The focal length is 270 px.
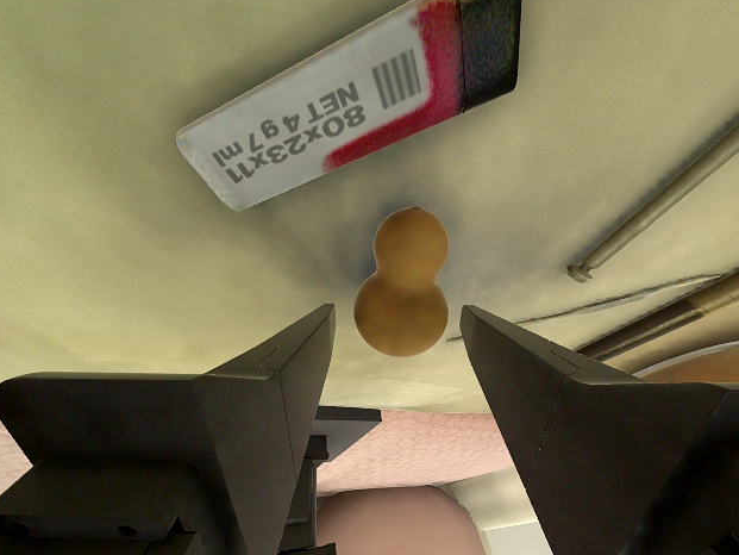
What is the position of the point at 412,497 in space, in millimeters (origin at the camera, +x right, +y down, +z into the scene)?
(132, 684, 829)

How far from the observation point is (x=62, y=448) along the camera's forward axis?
0.126 ft

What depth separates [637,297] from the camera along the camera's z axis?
143mm

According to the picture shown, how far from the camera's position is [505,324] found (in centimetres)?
8.4

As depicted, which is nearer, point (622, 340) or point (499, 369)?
point (499, 369)

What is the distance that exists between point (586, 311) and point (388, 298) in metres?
0.128

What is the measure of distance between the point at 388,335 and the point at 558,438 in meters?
0.047

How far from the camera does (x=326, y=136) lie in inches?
2.50

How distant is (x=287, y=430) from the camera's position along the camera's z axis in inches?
2.47

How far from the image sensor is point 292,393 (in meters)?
0.064

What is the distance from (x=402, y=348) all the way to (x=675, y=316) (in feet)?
0.571

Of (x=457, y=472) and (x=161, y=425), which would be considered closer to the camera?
(x=161, y=425)

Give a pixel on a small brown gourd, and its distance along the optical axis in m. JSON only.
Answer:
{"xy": [405, 268], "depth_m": 0.078}

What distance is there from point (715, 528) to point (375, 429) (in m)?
0.469

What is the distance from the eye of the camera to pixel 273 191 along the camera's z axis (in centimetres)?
7.1

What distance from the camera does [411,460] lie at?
581mm

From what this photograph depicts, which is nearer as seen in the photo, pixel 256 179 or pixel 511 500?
pixel 256 179

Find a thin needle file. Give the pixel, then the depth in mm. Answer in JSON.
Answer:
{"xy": [603, 305], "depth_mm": 145}

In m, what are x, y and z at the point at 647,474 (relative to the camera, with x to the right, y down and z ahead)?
(0.043, 0.030, 0.041)
